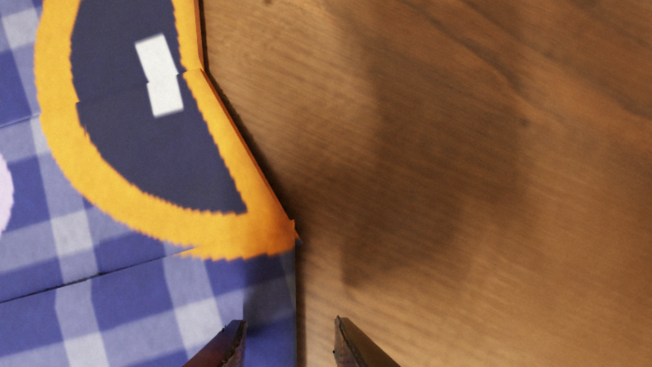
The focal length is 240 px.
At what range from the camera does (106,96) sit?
0.260ft

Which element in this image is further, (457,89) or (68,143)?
(457,89)

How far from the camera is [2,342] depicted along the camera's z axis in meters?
0.072

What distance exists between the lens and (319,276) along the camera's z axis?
0.104 meters

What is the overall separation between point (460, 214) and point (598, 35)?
9.4cm

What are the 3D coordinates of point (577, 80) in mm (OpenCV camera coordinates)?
(100, -44, 117)

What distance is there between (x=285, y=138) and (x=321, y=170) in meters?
0.020

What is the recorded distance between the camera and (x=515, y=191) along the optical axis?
116 millimetres

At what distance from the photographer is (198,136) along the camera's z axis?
8.4 cm

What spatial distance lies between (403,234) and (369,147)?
0.126 ft

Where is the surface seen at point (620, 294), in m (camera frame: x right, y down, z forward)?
(0.117, 0.044, 0.126)

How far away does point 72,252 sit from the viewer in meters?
0.077

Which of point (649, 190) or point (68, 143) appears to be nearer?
point (68, 143)

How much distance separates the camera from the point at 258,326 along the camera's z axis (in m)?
0.087

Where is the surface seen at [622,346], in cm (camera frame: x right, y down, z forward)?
(11.8, 6.5, 12.8)

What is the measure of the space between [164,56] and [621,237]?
19.9 centimetres

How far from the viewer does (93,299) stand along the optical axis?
75 millimetres

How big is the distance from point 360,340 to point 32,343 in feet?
0.367

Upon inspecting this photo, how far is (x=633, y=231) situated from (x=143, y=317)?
0.640ft

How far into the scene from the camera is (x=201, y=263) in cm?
8.2
